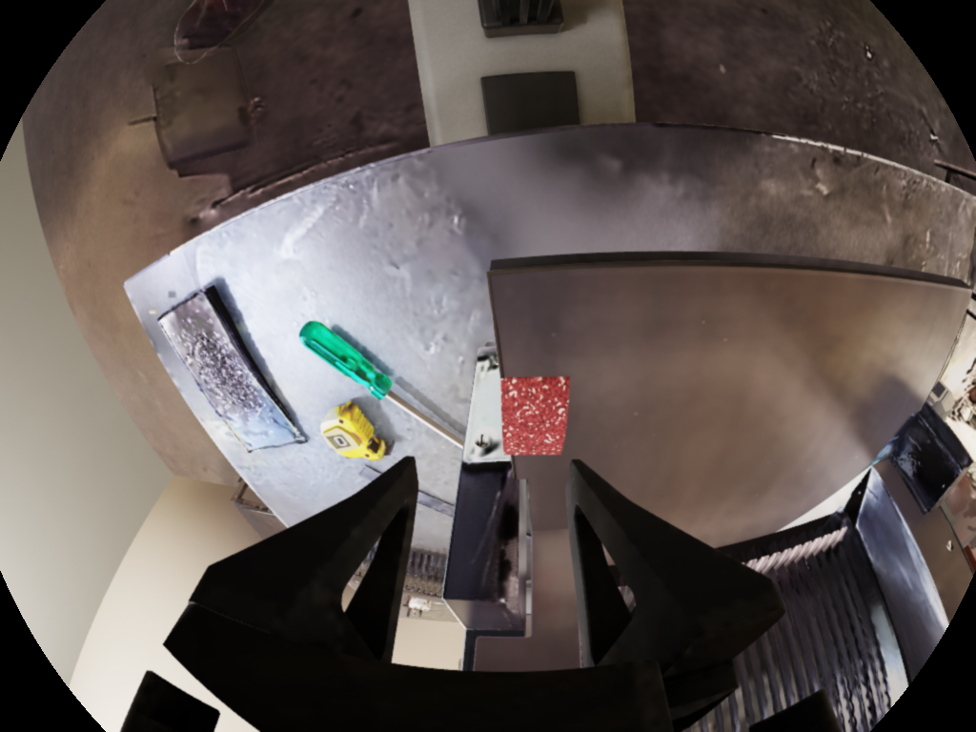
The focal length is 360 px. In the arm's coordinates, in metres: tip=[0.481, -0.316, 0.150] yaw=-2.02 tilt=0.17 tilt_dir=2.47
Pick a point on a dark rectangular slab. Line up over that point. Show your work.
Dark rectangular slab: pixel (212, 349)
Spot straight below the gripper: (505, 275)
Gap right in the image ≈ -0.302 m
Gap up in the image ≈ -0.068 m
Image right, in the arm's axes = (cos(yaw), sin(yaw)) = (cos(-2.02), sin(-2.02)) = (-0.434, -0.901)
Image up, in the arm's axes = (-sin(yaw), cos(yaw)) = (0.901, -0.434)
Move = gap right · image right + gap up · image up = -0.302 · (-0.434, -0.901) + (-0.068) · (0.901, -0.434) = (0.070, 0.302) m
Goal = tip + move = (0.481, -0.316) + (0.070, 0.302) = (0.551, -0.014) m
Distance to move = √(0.070² + 0.302²) = 0.310 m
Lined up before the move (within 0.02 m)? 0.310 ≥ 0.02, so no
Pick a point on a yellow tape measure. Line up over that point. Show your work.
Yellow tape measure: pixel (341, 437)
Spot straight below the gripper: (505, 275)
Gap right in the image ≈ -0.153 m
Gap up in the image ≈ -0.154 m
Image right, in the arm's axes = (cos(yaw), sin(yaw)) = (cos(-2.02), sin(-2.02)) = (-0.434, -0.901)
Image up, in the arm's axes = (-sin(yaw), cos(yaw)) = (0.901, -0.434)
Move = gap right · image right + gap up · image up = -0.153 · (-0.434, -0.901) + (-0.154) · (0.901, -0.434) = (-0.072, 0.205) m
Goal = tip + move = (0.481, -0.316) + (-0.072, 0.205) = (0.409, -0.111) m
Distance to move = √((-0.072)² + 0.205²) = 0.217 m
Lined up before the move (within 0.02 m)? 0.217 ≥ 0.02, so no
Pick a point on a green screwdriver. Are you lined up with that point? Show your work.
Green screwdriver: pixel (326, 344)
Spot straight below the gripper: (505, 275)
Gap right in the image ≈ -0.144 m
Gap up in the image ≈ -0.052 m
Image right, in the arm's axes = (cos(yaw), sin(yaw)) = (cos(-2.02), sin(-2.02)) = (-0.434, -0.901)
Image up, in the arm's axes = (-sin(yaw), cos(yaw)) = (0.901, -0.434)
Move = gap right · image right + gap up · image up = -0.144 · (-0.434, -0.901) + (-0.052) · (0.901, -0.434) = (0.016, 0.152) m
Goal = tip + move = (0.481, -0.316) + (0.016, 0.152) = (0.497, -0.164) m
Distance to move = √(0.016² + 0.152²) = 0.153 m
Lined up (within 0.02 m)? 0.153 ≥ 0.02, so no
